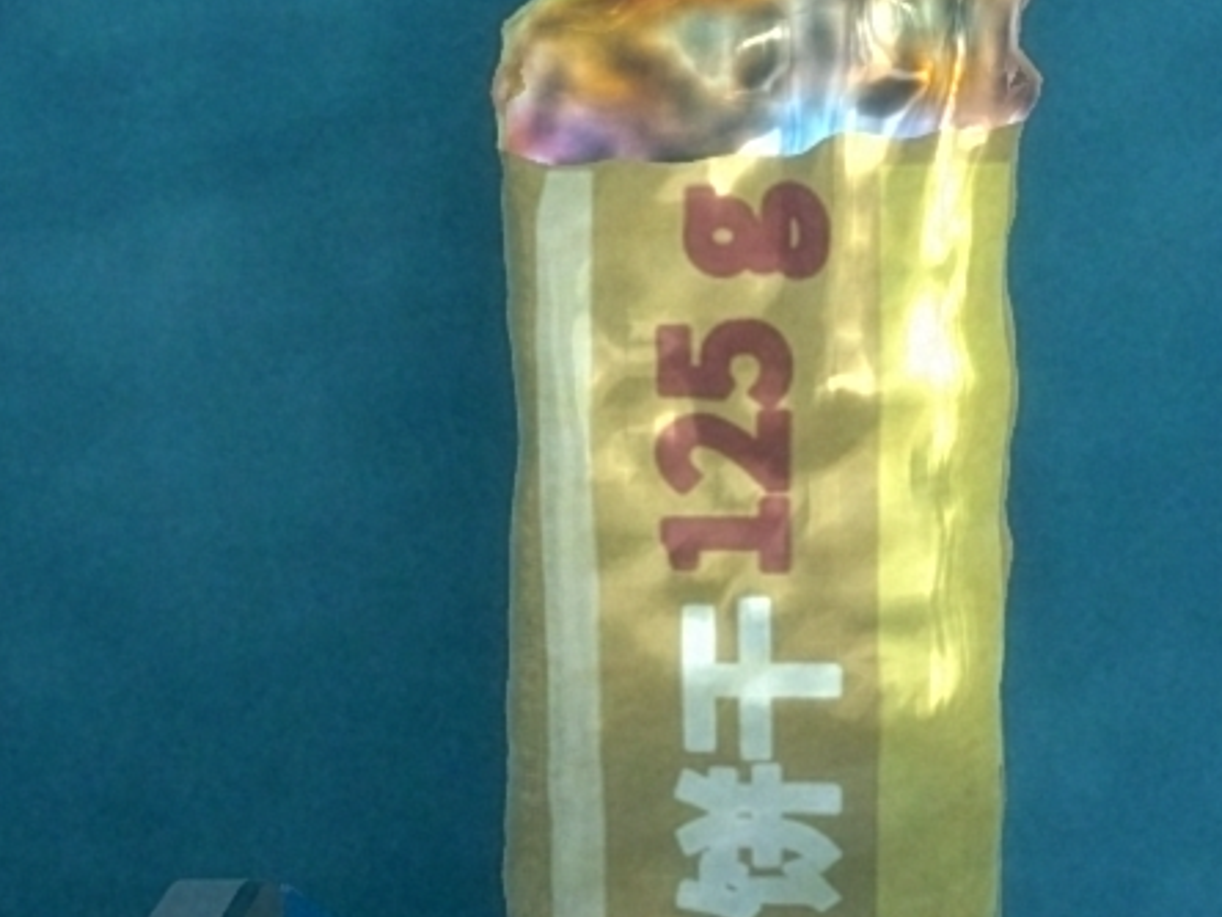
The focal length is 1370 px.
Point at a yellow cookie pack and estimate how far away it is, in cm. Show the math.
Pixel: (763, 560)
Edges: (517, 451), (1009, 463)
Span in pixels = √((1009 - 517)² + (463 - 451)²) = 492 px
Actual span ≈ 4.3 cm
Distance = focal length · actual span / span in pixels = 1370 · 4.3 / 492 = 12.0 cm
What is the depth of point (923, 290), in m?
0.11
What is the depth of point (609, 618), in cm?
12.1
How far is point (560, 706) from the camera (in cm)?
12.3
